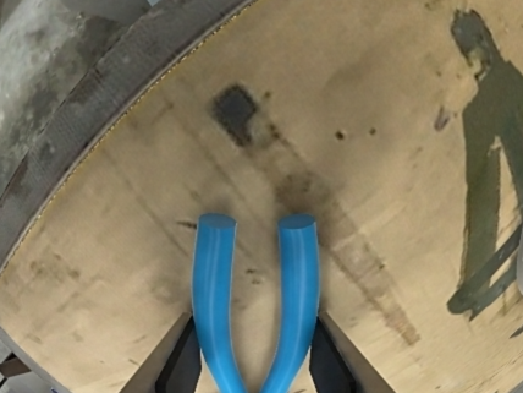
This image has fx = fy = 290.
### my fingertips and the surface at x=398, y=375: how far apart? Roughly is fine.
Approximately 10 cm

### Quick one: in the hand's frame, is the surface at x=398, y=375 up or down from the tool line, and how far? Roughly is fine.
Down 4 cm

